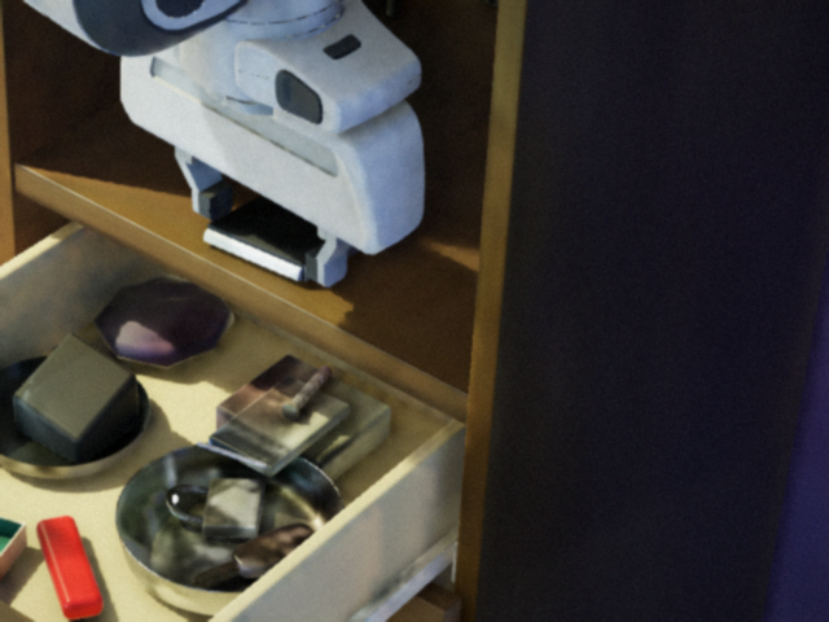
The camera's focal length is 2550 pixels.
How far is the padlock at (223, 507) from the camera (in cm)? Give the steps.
Physical size: about 5.2 cm
Edge pixels: (168, 507), (261, 507)
Apparent size = 261 - 168 = 93 px
Distance from the camera = focal length * physical size / apparent size = 2550 * 5.2 / 93 = 142.6 cm
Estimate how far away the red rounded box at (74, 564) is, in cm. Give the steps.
Physical size: about 2.3 cm
Edge pixels: (49, 574), (89, 560)
Apparent size = sqrt((89 - 49)^2 + (574 - 560)^2) = 42 px
Distance from the camera = focal length * physical size / apparent size = 2550 * 2.3 / 42 = 139.6 cm
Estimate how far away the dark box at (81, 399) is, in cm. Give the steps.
Physical size: about 6.3 cm
Edge pixels: (49, 448), (110, 357)
Apparent size = sqrt((110 - 49)^2 + (448 - 357)^2) = 110 px
Distance from the camera = focal length * physical size / apparent size = 2550 * 6.3 / 110 = 146.0 cm
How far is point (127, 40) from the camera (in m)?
1.213
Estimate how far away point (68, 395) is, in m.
1.472
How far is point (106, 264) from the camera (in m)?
1.571
